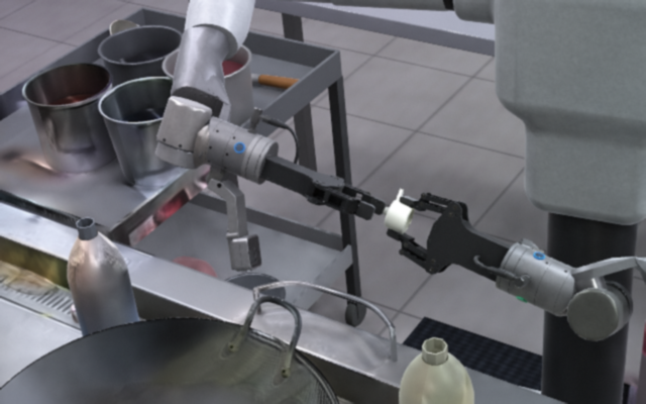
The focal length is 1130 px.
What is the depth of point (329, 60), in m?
2.421
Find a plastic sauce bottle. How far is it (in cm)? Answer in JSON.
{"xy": [108, 287], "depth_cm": 160.8}
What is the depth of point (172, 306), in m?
1.776
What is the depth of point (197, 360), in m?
1.508
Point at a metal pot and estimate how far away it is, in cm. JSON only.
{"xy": [76, 145], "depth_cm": 218.2}
